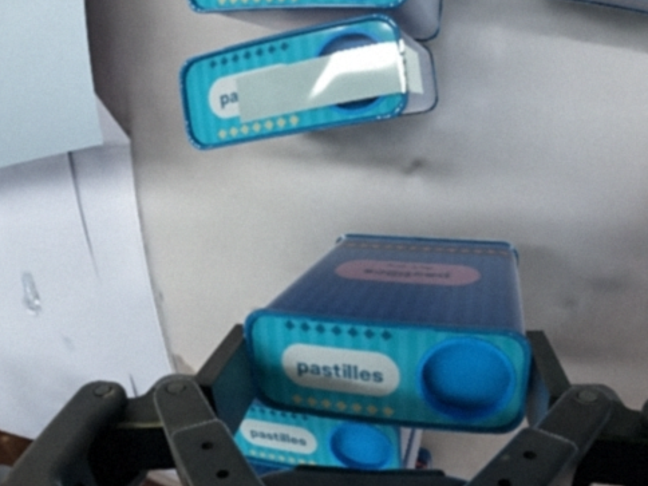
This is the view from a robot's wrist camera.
Distance from the spot at pixel 324,395 to the spot at pixel 82,326?
a: 281 millimetres
b: 462 millimetres

a: 281 millimetres

distance from camera to the candy tin @ 259,86?
a: 110 millimetres
b: 369 millimetres
c: 246 millimetres
d: 165 millimetres

d: 165 millimetres

How far is the spot at pixel 613,438 to the candy tin @ 259,86?
a: 276 millimetres
b: 148 millimetres
c: 43 millimetres
d: 79 millimetres

b: 148 millimetres

What distance separates the spot at pixel 205,131 from the camera?
a: 108 millimetres
b: 176 millimetres

b: 176 millimetres

the depth at the spot at pixel 82,326?
a: 356 millimetres
b: 758 millimetres

a: 356 millimetres

